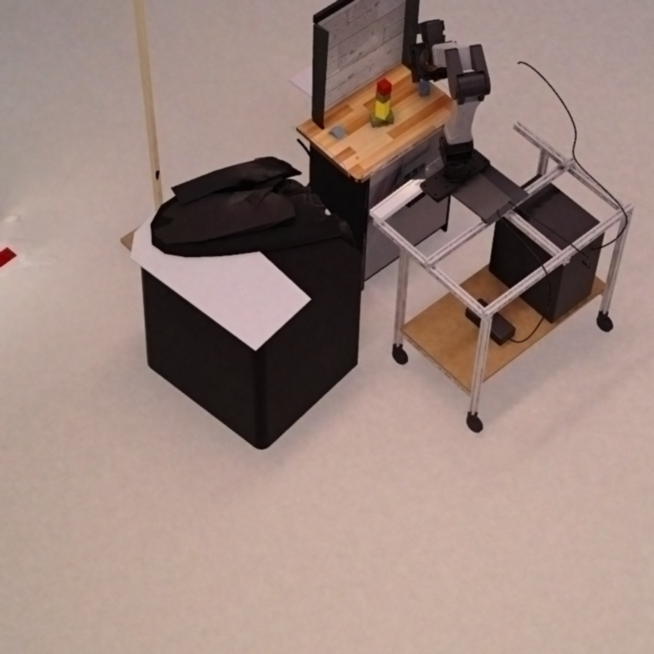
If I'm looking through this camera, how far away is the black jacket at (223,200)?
446 centimeters
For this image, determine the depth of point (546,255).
451 centimeters
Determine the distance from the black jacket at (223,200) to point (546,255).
86 centimeters
